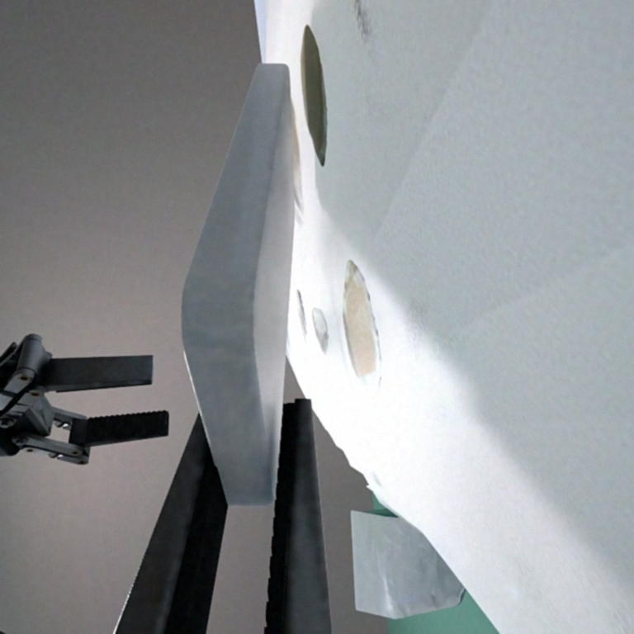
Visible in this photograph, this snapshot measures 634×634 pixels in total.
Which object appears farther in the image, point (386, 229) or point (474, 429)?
point (386, 229)

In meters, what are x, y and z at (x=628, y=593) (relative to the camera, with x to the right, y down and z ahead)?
(0.044, 0.039, 0.067)

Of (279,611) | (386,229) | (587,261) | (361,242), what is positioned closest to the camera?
(587,261)

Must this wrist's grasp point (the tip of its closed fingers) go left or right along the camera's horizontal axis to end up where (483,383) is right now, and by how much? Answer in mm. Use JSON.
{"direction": "right", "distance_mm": 51}

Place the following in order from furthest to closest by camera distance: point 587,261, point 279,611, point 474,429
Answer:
1. point 474,429
2. point 279,611
3. point 587,261

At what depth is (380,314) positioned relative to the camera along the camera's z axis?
6.45 inches

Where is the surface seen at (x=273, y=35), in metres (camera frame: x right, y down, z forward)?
(-0.027, -0.178, 0.296)

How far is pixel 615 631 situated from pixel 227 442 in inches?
2.95

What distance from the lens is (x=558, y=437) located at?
76 millimetres

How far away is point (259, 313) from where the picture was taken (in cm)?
9.3

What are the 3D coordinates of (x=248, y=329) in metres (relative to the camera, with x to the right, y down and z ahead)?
(-0.012, 0.002, 0.083)

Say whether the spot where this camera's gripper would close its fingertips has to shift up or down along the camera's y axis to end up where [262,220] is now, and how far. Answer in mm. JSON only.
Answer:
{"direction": "up", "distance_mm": 53}

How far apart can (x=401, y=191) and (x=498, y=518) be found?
3.21 inches

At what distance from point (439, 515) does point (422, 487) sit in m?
0.013

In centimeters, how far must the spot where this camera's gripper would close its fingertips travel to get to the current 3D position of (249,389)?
4.5

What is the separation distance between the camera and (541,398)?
79 mm

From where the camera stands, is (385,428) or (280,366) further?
(385,428)

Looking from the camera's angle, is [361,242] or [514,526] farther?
[361,242]

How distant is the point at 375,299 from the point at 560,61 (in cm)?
11.0

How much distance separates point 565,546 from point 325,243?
7.00 inches

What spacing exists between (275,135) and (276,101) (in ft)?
0.089

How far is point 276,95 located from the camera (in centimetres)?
16.0

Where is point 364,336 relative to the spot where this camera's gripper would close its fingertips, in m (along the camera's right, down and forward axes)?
(0.035, -0.025, 0.051)

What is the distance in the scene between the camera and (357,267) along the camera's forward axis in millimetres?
176

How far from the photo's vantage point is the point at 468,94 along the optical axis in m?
0.083

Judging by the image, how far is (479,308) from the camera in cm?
9.4

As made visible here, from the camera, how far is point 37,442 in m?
0.356
